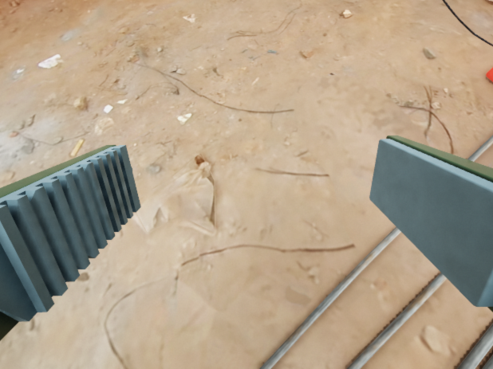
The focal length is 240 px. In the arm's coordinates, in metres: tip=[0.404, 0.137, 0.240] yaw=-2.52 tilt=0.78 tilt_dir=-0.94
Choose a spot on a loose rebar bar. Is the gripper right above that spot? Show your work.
Loose rebar bar: at (349, 280)
Spot straight below the gripper: (258, 246)
Error right in the picture: about 0.103 m
Error up in the picture: about -0.042 m
Picture right, in the arm's axes = (cos(yaw), sin(yaw)) = (cos(-2.52), sin(-2.52)) = (-0.813, -0.582)
Picture up, in the arm's axes = (-sin(yaw), cos(yaw)) = (0.582, -0.813)
Move = error right * picture right + error up * picture up = 0.103 * (-0.813, -0.582) + (-0.042) * (0.582, -0.813) = (-0.108, -0.026) m
Goal = tip + move = (0.404, 0.137) + (-0.108, -0.026) = (0.296, 0.111) m
Distance to move = sqrt((-0.108)^2 + (-0.026)^2) = 0.111 m
Lined up (within 0.02 m)? 0.111 >= 0.02, so no
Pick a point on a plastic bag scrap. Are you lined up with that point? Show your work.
Plastic bag scrap: at (189, 195)
Spot straight below the gripper: (258, 246)
Error right in the picture: about -0.094 m
Error up in the picture: about 0.073 m
Picture right, in the arm's axes = (cos(yaw), sin(yaw)) = (cos(-2.52), sin(-2.52)) = (-0.813, -0.582)
Picture up, in the arm's axes = (-sin(yaw), cos(yaw)) = (0.582, -0.813)
Move = error right * picture right + error up * picture up = -0.094 * (-0.813, -0.582) + 0.073 * (0.582, -0.813) = (0.119, -0.005) m
Goal = tip + move = (0.404, 0.137) + (0.119, -0.005) = (0.523, 0.132) m
Distance to move = sqrt(0.119^2 + (-0.005)^2) = 0.119 m
Lined up (within 0.02 m)? 0.119 >= 0.02, so no
